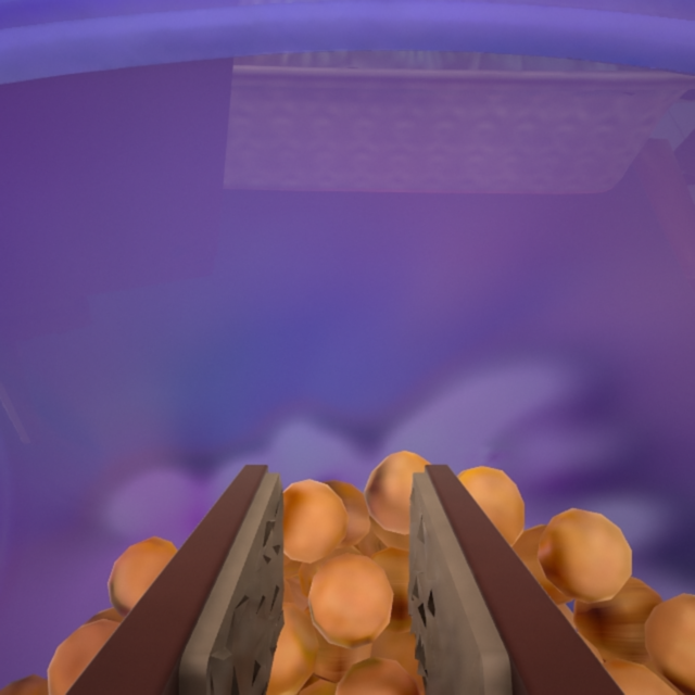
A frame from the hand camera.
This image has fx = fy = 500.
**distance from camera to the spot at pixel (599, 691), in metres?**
0.032 metres.

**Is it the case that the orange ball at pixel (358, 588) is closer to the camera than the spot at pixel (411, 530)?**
No.

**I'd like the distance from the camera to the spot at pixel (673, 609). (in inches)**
3.6 inches.

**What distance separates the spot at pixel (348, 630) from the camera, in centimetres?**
9.4 centimetres.

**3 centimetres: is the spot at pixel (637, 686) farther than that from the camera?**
Yes.

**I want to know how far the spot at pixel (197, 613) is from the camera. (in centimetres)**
4.0 centimetres.

